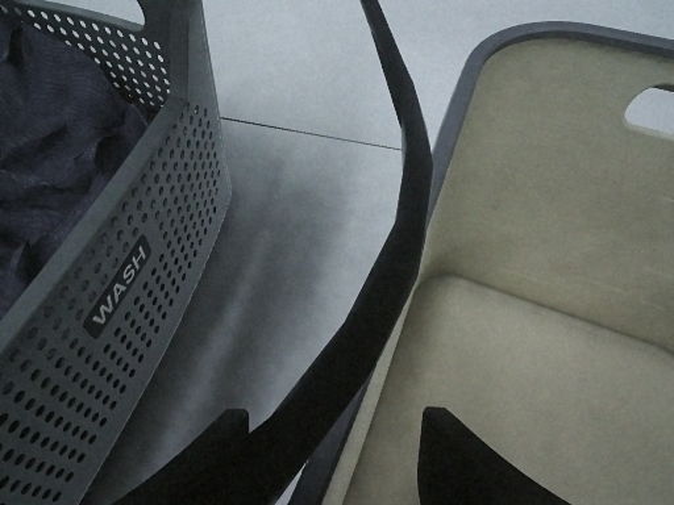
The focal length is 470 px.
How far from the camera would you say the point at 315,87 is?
51.0 centimetres

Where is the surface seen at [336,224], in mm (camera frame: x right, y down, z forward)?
(-1, -25, 412)

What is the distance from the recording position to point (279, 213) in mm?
415

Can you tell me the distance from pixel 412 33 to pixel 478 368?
421 millimetres

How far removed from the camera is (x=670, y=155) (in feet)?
0.803

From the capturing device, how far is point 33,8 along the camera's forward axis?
0.347 m

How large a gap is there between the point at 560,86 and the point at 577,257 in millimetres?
129

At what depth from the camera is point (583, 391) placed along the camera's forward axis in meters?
0.338

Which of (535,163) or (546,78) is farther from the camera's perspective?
(535,163)

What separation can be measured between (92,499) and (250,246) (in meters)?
0.204

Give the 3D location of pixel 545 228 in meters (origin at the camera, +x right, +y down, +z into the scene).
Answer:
(0.137, -0.016, 0.308)

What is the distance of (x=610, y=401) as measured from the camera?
0.335 m

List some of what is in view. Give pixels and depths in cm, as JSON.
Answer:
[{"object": "grey plastic basket", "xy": [181, 24], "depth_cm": 23.8}]

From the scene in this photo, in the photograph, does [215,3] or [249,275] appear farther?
[215,3]

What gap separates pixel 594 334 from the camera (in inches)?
14.28

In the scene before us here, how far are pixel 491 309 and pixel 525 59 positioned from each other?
0.661 feet

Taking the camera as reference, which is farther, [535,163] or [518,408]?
[518,408]

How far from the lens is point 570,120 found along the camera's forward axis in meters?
0.248
